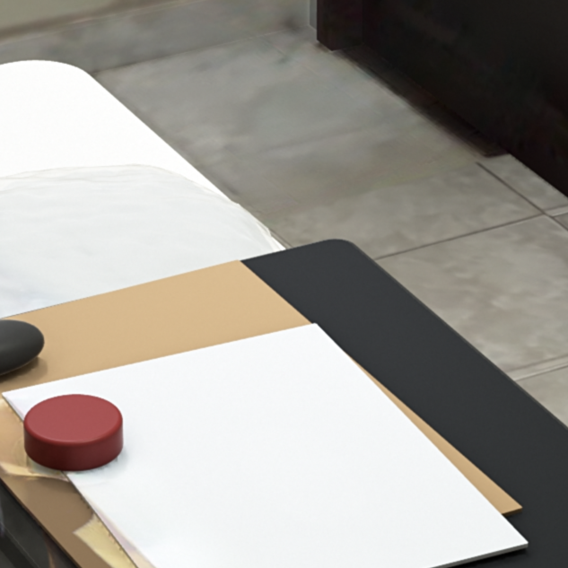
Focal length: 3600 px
What's the distance to the short red cylinder at (96,430) from the camera position?
A) 0.97 m B) 2.09 m
Answer: B
Where along the depth axis is the spot at (456,349), counting from the camera?
A) 2.24 m B) 4.69 m C) 1.07 m
Answer: A
How far away from the viewer does the spot at (319,380) sit?
A) 2.19 m B) 4.25 m
Answer: A
What's the camera depth reading for the spot at (389,460)?
A) 2.11 m B) 3.63 m
Answer: A
depth of the spot at (247,378)
A) 4.31 m B) 1.56 m C) 2.19 m D) 3.07 m
Answer: C
Work out how far the spot at (409,301) is from the camera's viewpoint.
A) 2.29 m B) 4.56 m
Answer: A
Checking: how far is the spot at (247,378) from the short red cylinder at (96,430)?
A) 0.38 m B) 0.65 m C) 0.13 m D) 0.23 m
Answer: C
